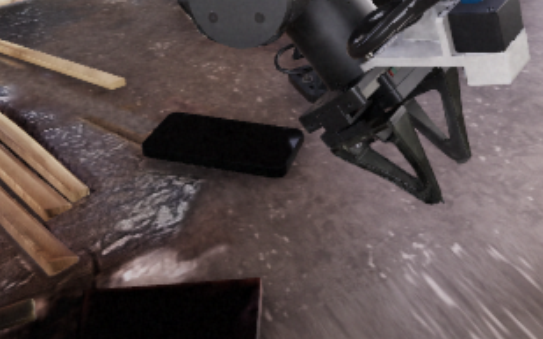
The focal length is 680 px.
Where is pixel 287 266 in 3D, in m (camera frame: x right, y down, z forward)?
(0.012, 0.076, 0.532)

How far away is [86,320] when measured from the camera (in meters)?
0.491

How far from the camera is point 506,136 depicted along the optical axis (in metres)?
0.642

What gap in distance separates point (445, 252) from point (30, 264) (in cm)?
33.9

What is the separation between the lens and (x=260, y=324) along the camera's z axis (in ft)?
1.594

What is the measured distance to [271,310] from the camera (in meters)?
0.496

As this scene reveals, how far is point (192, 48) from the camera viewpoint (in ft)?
2.926

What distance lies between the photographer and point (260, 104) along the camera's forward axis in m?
0.747

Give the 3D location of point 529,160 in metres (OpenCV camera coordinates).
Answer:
(0.231, -0.008, 0.607)

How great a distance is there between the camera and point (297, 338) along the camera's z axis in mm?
472

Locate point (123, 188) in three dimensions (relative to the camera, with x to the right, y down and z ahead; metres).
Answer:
(-0.140, 0.018, 0.642)

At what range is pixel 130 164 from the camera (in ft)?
2.217

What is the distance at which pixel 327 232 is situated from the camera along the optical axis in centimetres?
55.9
